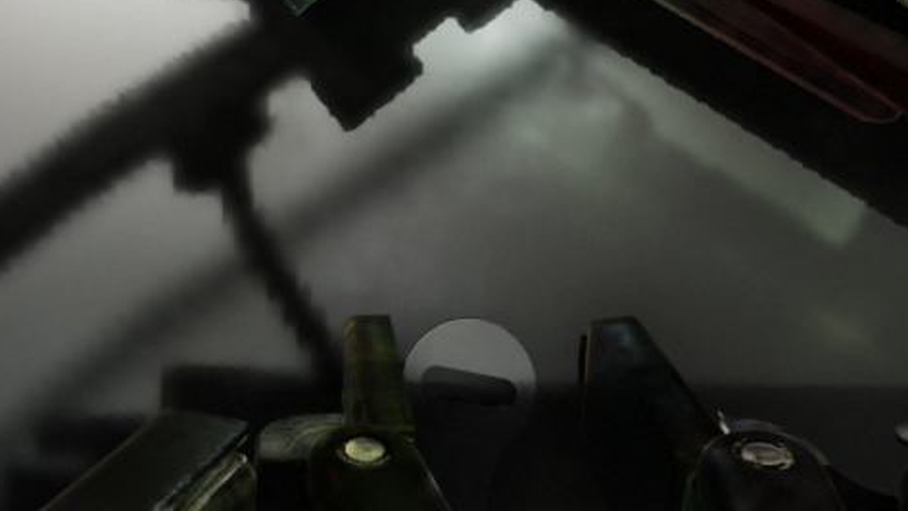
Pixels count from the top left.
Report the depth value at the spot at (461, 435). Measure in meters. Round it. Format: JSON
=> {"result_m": 0.18}
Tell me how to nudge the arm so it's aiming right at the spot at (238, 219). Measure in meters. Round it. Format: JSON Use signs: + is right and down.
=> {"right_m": -0.04, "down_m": -0.02}
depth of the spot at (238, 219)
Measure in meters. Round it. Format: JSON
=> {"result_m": 0.18}
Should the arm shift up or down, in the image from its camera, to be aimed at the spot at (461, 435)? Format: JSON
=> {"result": "down"}
